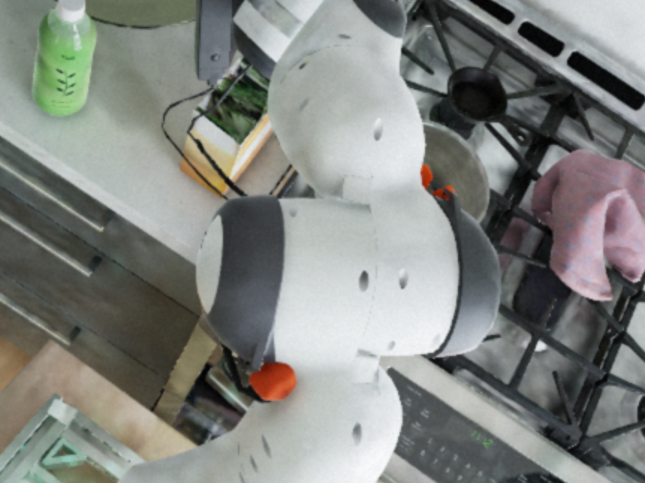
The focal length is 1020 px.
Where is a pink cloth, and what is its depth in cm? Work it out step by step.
Pixel: (617, 213)
Edge pixels: (582, 149), (605, 300)
Span in pixels = √((605 - 582)² + (300 - 149)²) = 153 px
Physical span ≈ 22.7 cm
Depth = focal length × physical span / span in pixels = 1020 × 22.7 / 153 = 151.3 cm
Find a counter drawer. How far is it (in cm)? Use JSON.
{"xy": [132, 320], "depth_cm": 160.3}
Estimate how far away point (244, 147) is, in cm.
125.5
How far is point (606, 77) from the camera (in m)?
1.579
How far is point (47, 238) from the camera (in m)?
1.522
